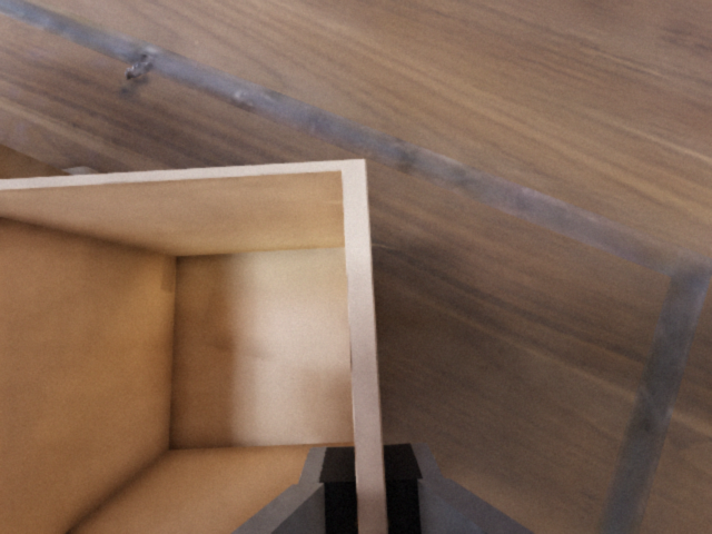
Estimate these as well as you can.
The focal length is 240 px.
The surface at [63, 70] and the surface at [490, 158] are 13.2 inches apart.
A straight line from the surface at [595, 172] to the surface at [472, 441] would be 7.9 inches long.
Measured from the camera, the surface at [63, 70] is 7.6 inches away.
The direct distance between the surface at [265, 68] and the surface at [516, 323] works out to 10.2 inches.
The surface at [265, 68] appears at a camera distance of 7.4 inches.
